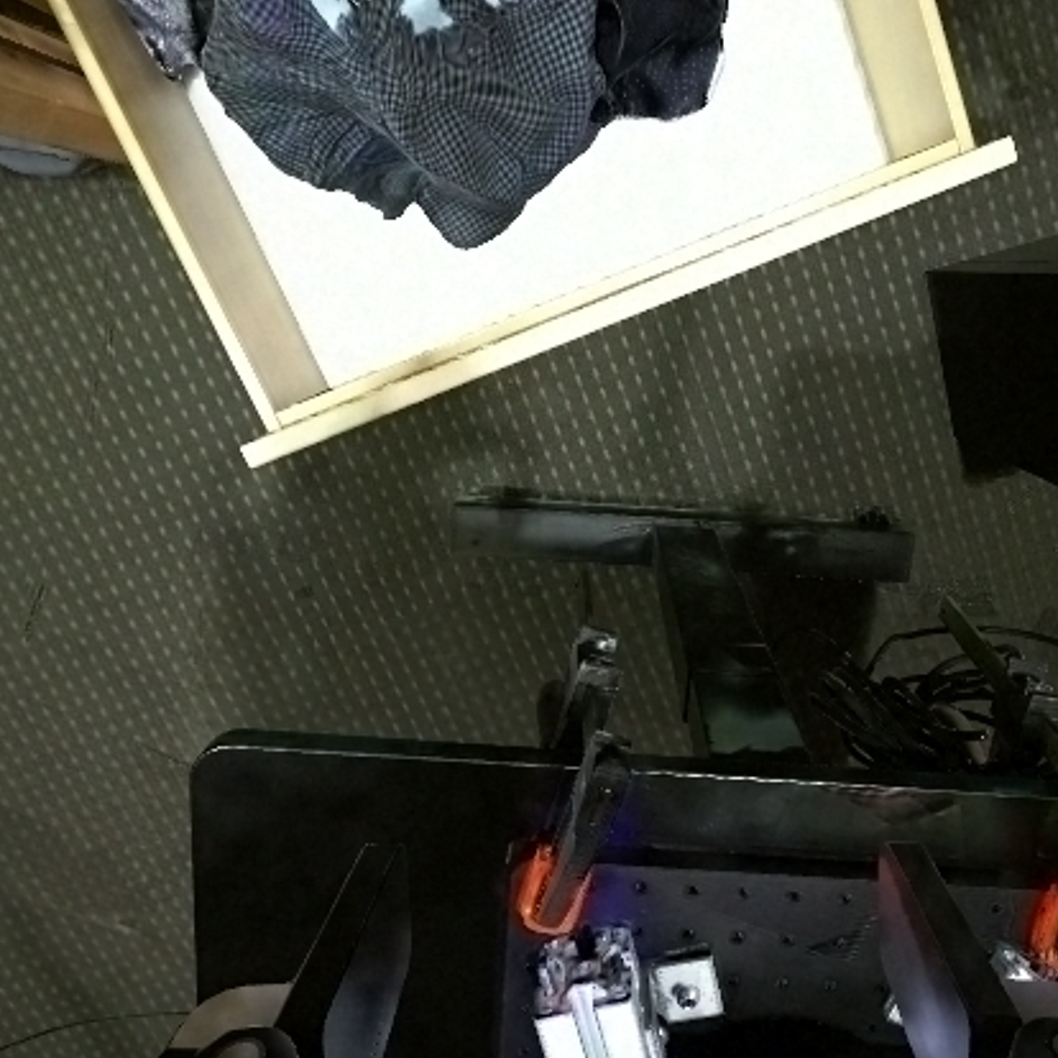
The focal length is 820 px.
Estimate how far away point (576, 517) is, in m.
1.07
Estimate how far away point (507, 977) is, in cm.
41.0
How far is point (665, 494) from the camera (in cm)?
114.3
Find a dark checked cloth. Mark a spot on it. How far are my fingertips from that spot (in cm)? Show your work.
Where the fingertips would meet: at (642, 865), depth ≈ 14.4 cm
Dark checked cloth: at (497, 57), depth ≈ 63.2 cm
Forward = object depth - fingertip depth = 63.2 - 14.4 = 48.8 cm
Right of the fingertips ≈ -10.1 cm
Down from the fingertips ≈ -37.9 cm
Total distance = √(forward² + right² + down²) = √(48.8² + (-10.1)² + (-37.9)²) = 62.6 cm
